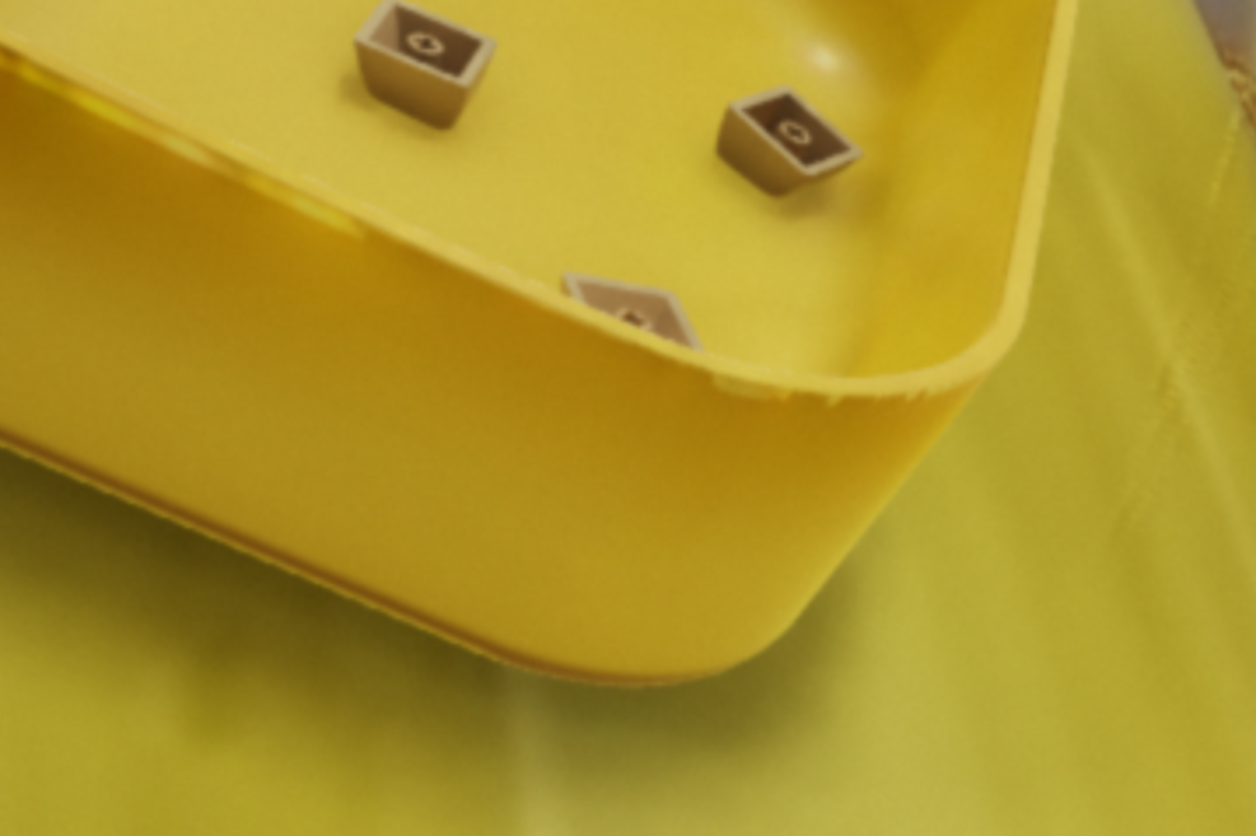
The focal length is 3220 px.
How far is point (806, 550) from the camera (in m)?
0.394
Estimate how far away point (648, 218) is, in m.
0.491
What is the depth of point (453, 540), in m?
0.379
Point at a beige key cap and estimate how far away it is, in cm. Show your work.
Pixel: (390, 57)
Opposite edges: (353, 35), (479, 89)
Size in pixels = √((479 − 353)² + (89 − 35)²) = 137 px
Actual size ≈ 2.0 cm
Depth = focal length × actual size / size in pixels = 3220 × 2.0 / 137 = 47.0 cm
